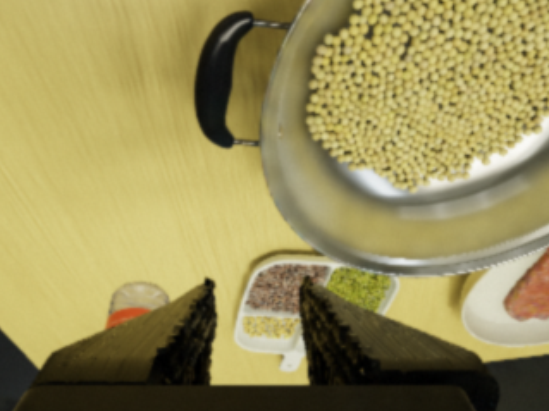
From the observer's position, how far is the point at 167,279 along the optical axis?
1.489ft

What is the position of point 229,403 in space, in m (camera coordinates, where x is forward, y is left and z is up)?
(0.065, 0.007, -0.030)

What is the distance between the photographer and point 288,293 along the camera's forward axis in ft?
1.52

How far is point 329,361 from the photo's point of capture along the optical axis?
0.10 metres

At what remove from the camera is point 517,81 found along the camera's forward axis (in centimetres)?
33.5

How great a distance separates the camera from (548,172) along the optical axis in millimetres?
362

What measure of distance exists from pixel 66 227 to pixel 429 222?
323 millimetres

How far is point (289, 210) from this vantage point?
30.5 centimetres

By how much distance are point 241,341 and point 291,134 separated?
290 millimetres

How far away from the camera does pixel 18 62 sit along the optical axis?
0.964ft

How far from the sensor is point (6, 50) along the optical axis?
11.33 inches

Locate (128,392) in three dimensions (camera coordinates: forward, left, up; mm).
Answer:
(66, 23, -29)

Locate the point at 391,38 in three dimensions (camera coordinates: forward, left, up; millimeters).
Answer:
(304, -77, 111)

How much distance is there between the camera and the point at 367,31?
298mm
